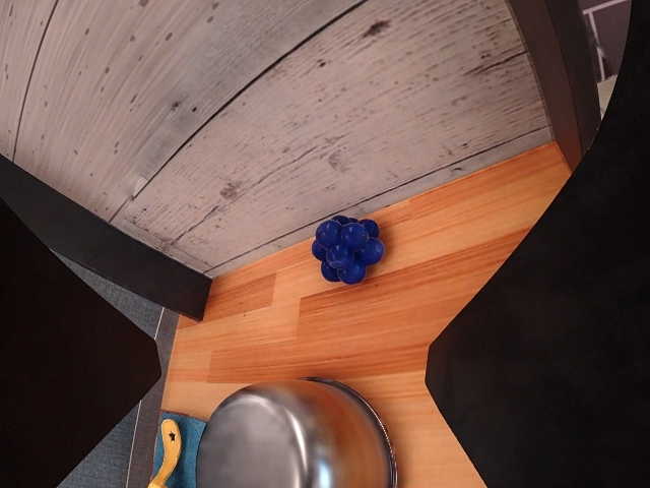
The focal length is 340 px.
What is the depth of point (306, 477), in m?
0.111
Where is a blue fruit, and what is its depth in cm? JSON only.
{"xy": [352, 239], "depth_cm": 19.0}
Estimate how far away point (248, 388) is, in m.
0.158
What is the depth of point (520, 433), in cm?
3.9
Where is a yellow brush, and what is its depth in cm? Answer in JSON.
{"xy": [175, 451], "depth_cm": 22.7}
